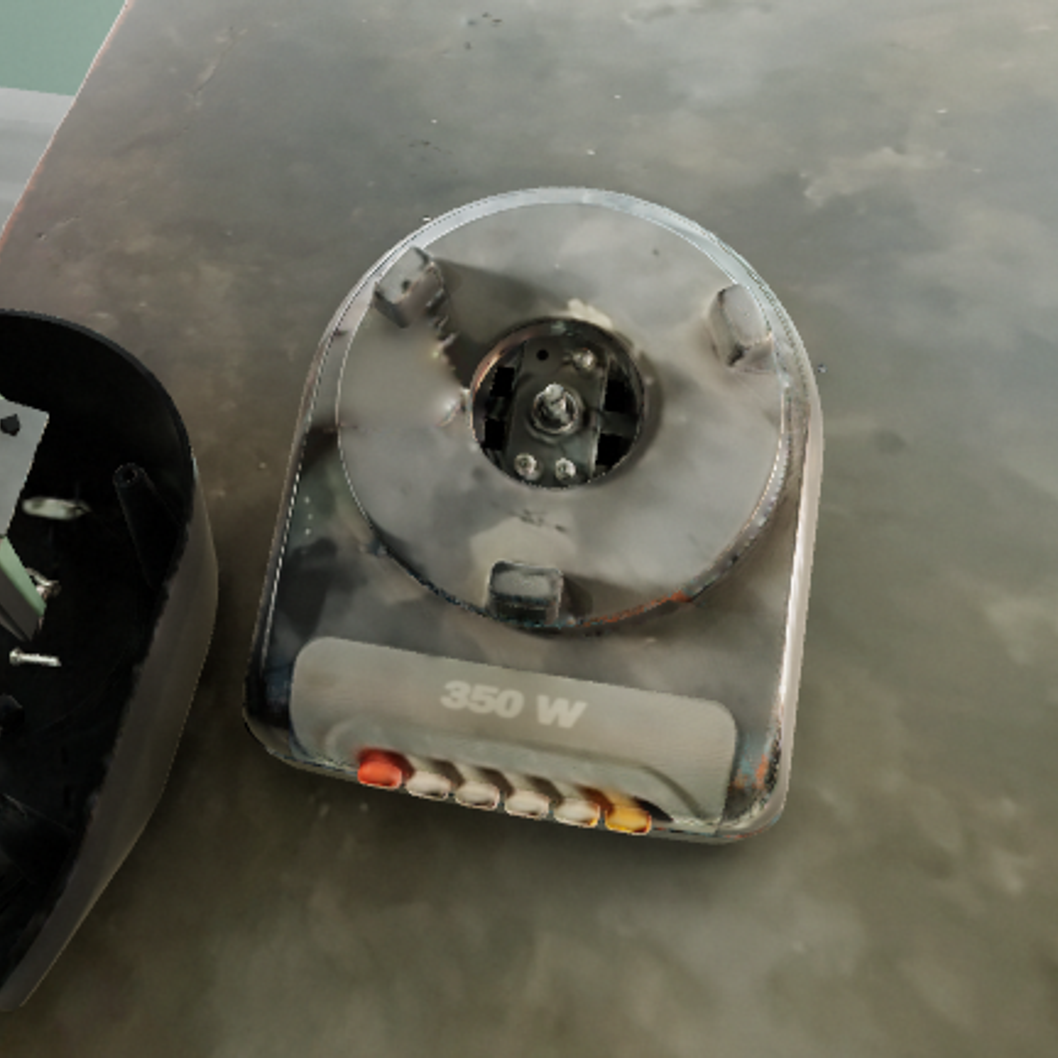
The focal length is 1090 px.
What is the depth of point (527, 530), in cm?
26.7
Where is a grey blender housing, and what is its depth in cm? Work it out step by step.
Pixel: (564, 660)
Endpoints: (501, 812), (614, 193)
Size in the image = sqrt((614 - 501)**2 + (812 - 193)**2) = 629 px
Actual size ~ 16.2 cm
Depth = focal length * actual size / size in the image = 1090 * 16.2 / 629 = 28.1 cm
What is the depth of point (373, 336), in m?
0.28
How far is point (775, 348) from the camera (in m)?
0.28
